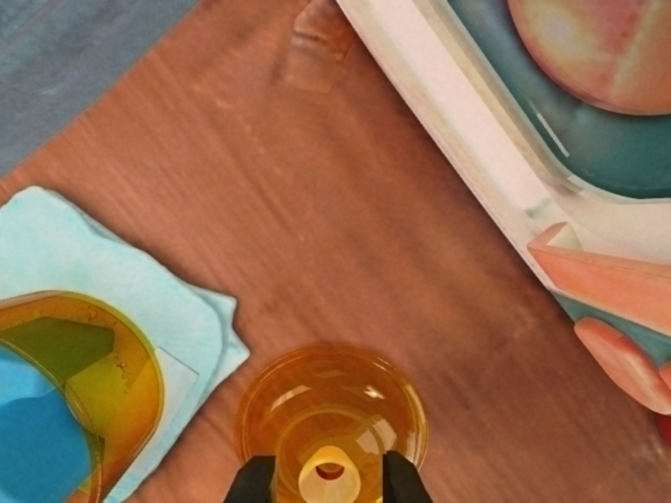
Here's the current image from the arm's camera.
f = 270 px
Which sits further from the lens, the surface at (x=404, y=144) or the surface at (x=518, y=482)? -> the surface at (x=518, y=482)
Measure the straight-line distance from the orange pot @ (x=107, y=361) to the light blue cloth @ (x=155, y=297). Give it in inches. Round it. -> ~1 inch
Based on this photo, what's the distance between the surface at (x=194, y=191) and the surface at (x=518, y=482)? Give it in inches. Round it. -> ~8 inches
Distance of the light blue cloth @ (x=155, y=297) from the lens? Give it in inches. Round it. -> ~4 inches
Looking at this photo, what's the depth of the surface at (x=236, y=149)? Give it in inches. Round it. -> ~4 inches
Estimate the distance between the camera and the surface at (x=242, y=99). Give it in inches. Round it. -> ~4 inches
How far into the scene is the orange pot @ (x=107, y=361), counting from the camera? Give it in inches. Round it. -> ~4 inches
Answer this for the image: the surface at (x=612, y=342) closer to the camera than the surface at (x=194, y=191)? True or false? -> true
